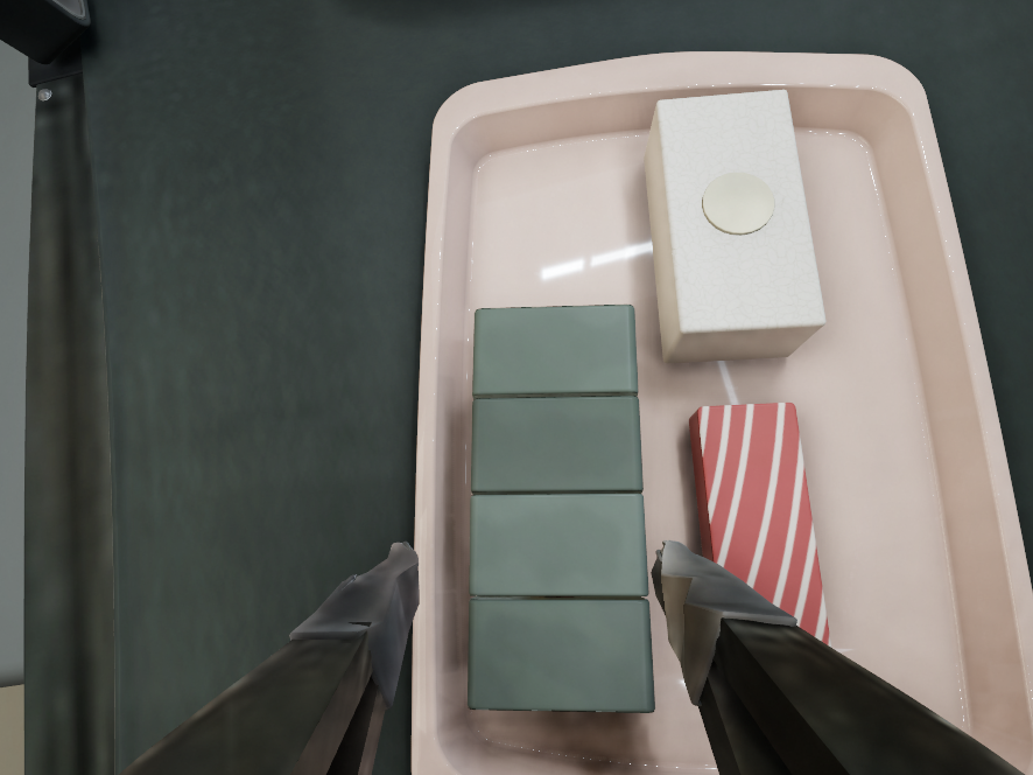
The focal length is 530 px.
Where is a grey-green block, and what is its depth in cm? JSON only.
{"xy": [608, 426], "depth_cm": 11.4}
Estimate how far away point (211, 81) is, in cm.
19.4
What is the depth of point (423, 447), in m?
0.145
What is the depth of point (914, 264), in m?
0.152
